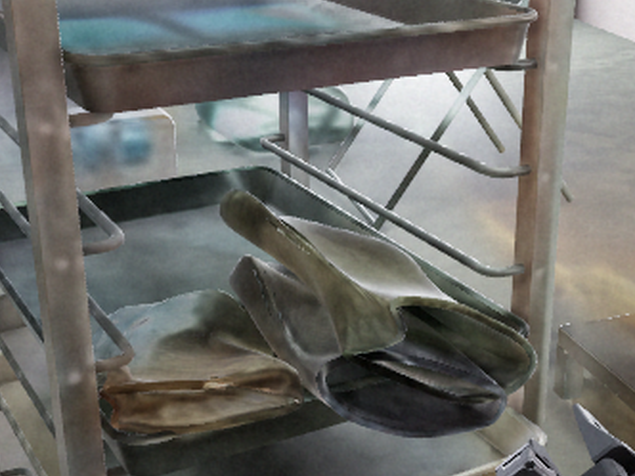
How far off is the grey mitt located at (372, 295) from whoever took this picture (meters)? ~0.821 metres.
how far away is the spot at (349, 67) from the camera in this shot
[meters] ~0.846 metres.
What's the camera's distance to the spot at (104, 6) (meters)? ~1.181 metres.
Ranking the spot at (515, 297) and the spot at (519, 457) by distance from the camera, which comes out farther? The spot at (515, 297).
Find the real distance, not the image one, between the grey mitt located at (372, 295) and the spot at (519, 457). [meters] ~0.245 metres.
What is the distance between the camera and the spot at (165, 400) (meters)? ~0.880 metres.
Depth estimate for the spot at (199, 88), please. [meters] ~0.796 metres.
